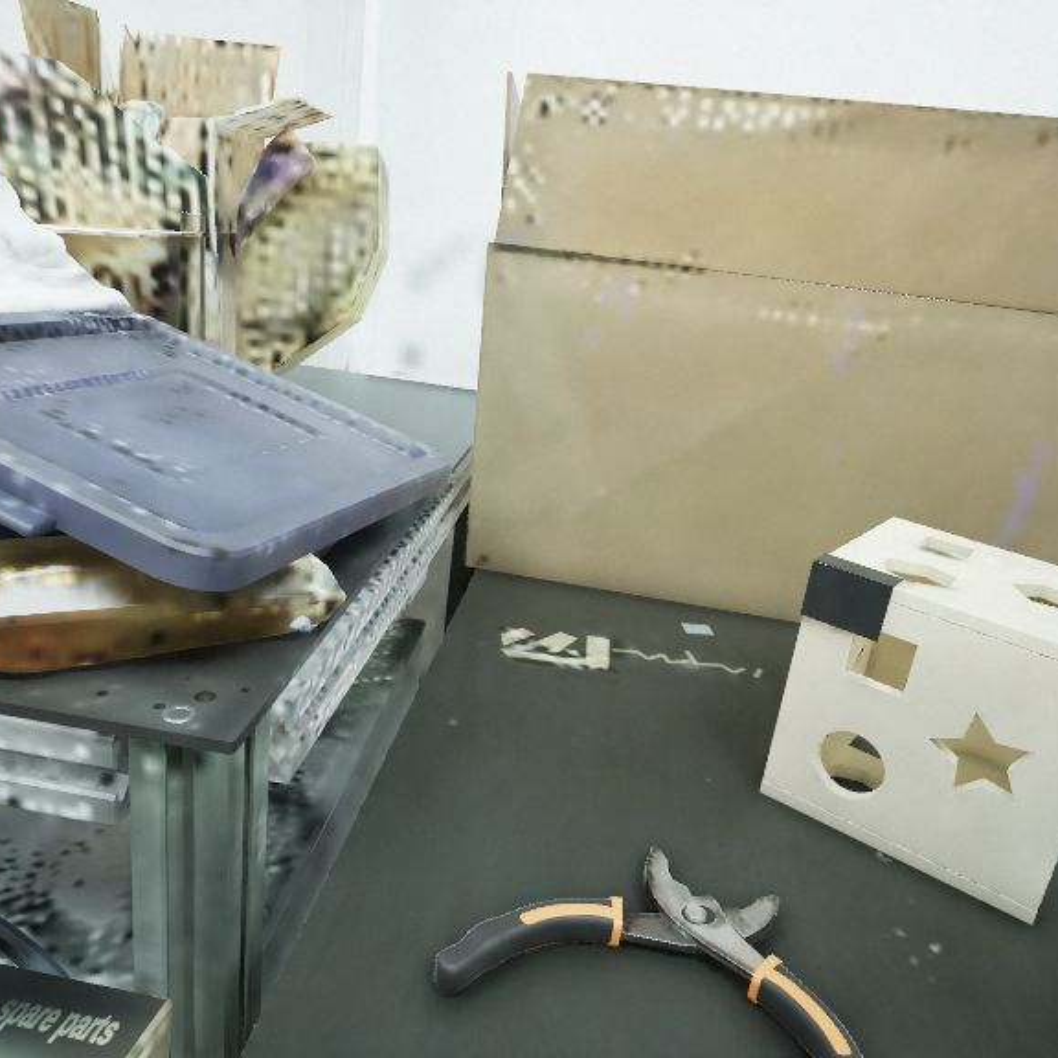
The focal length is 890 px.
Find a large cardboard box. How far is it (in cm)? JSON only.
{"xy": [652, 265], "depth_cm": 66.4}
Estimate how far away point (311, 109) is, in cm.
81.3
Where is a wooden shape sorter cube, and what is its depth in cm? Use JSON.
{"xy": [1046, 671], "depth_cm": 40.4}
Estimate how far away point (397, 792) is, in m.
0.467
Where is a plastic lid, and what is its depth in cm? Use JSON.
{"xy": [226, 487], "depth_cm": 45.6}
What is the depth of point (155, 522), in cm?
36.4
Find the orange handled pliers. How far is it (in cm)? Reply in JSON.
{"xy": [700, 934], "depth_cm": 38.1}
